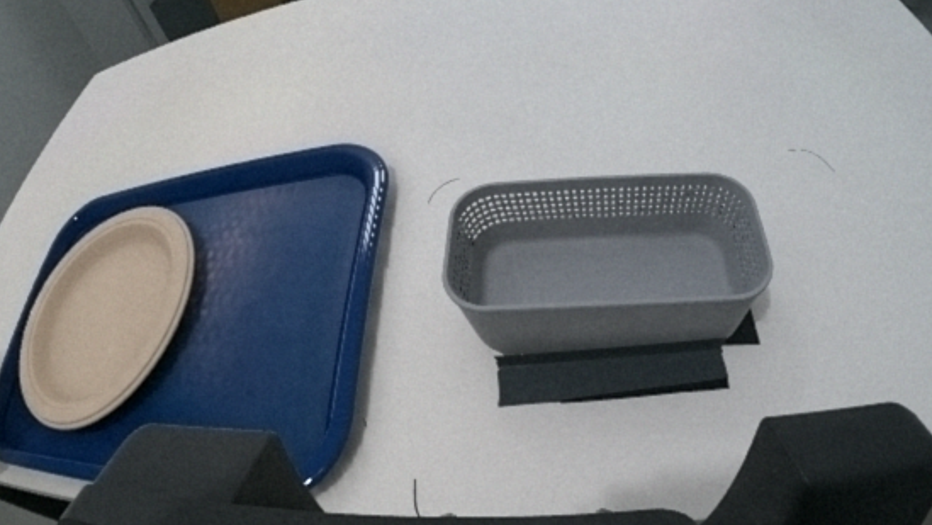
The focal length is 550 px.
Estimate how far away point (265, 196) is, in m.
0.455
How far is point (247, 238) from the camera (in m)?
0.430
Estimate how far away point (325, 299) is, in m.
0.383
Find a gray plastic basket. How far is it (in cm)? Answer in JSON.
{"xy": [659, 328], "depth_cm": 30.7}
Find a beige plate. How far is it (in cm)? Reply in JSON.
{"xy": [70, 352], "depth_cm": 39.4}
